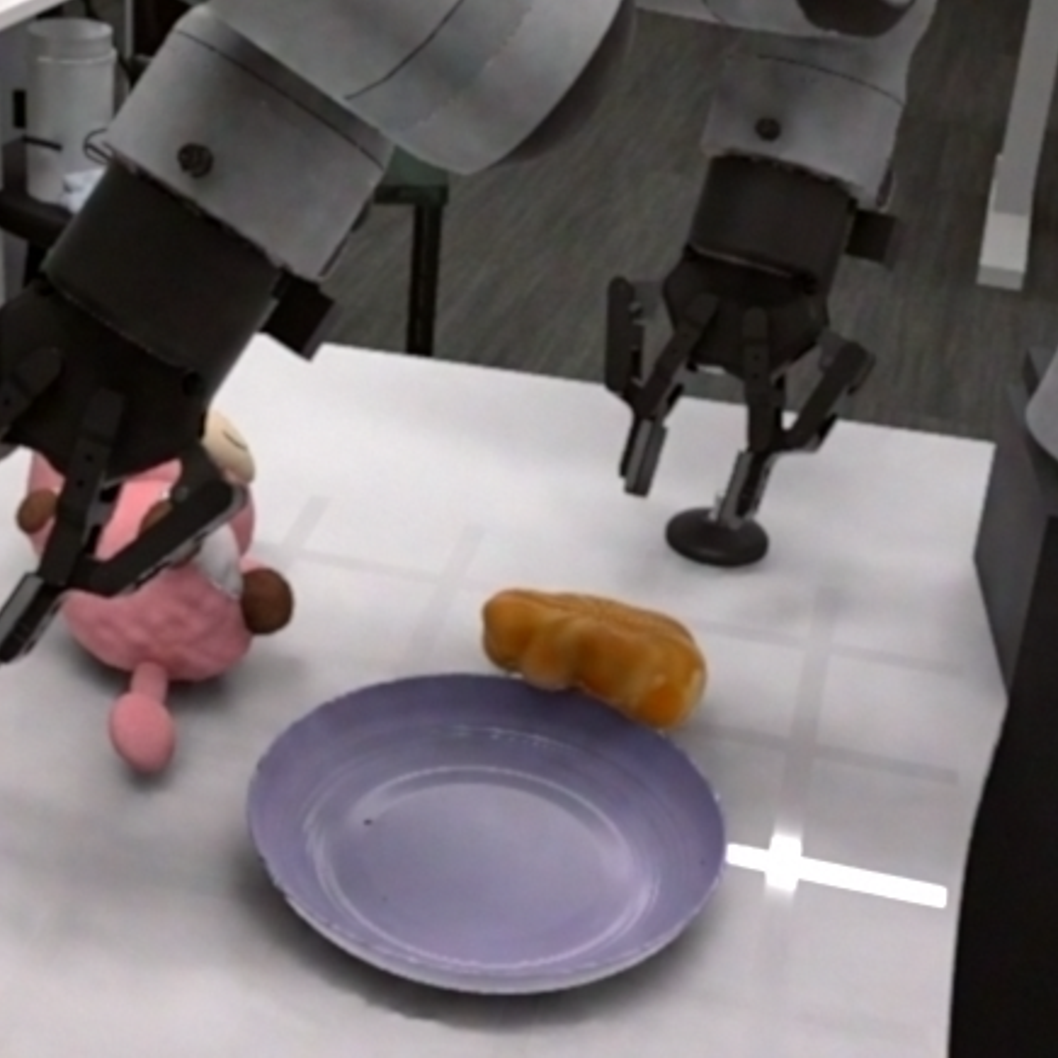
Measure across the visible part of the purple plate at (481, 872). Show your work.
Physical span: about 19.5 cm
Opposite edges: (250, 832), (727, 832)
Span in pixels = 727 - 250 = 477 px
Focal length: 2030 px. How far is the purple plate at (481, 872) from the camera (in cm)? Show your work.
Distance from the camera = focal length * physical span / span in pixels = 2030 * 19.5 / 477 = 83.0 cm
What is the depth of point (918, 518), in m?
1.139
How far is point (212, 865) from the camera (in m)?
0.836
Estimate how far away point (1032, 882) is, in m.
1.017
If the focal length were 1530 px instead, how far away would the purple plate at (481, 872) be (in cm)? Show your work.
Distance from the camera = focal length * physical span / span in pixels = 1530 * 19.5 / 477 = 62.5 cm
